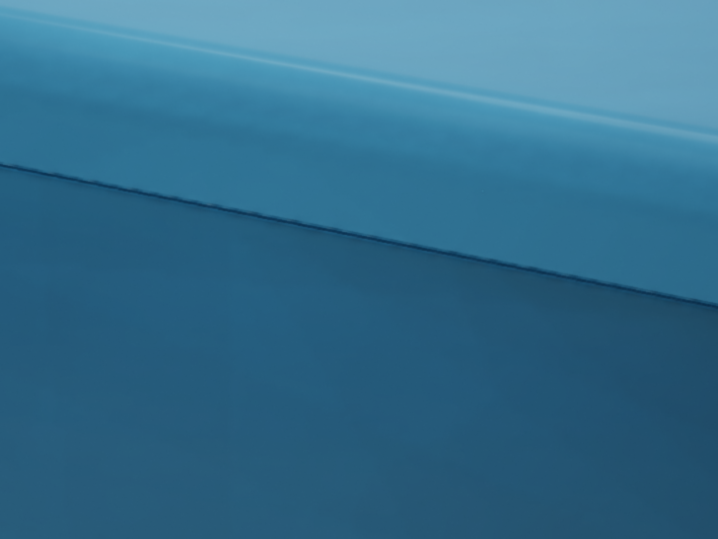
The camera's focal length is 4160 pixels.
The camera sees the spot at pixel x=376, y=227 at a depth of 36.4cm.
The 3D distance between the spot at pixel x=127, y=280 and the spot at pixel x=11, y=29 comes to 2.6cm.
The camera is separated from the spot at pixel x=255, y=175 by 37.1cm.
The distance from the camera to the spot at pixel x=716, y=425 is 35.0cm.
